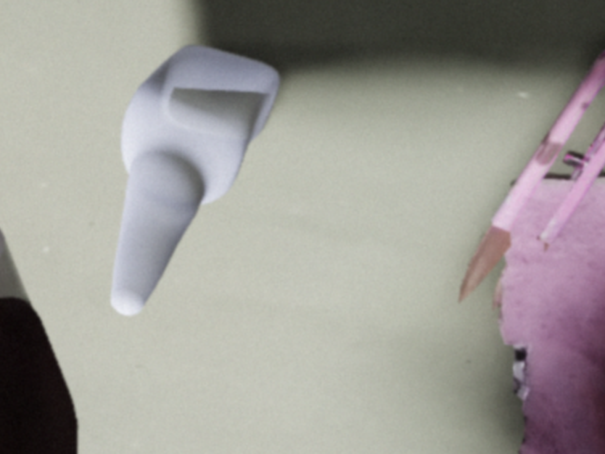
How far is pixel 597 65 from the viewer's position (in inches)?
8.24

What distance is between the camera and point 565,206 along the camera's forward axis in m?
0.233

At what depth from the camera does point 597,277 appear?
251 mm

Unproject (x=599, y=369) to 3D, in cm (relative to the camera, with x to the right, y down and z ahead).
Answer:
(10.5, 5.0, 25.8)

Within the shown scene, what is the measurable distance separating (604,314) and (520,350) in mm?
32

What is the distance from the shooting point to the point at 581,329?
258 millimetres

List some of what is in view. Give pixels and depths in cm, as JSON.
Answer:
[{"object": "pink cloth", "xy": [575, 419], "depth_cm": 26.1}]

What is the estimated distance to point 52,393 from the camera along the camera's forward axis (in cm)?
10.2

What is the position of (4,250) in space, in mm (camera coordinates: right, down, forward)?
(-36, 3, 99)

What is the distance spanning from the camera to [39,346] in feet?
0.328

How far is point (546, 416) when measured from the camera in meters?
0.268

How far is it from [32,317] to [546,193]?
0.175 m

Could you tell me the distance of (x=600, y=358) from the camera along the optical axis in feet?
0.847
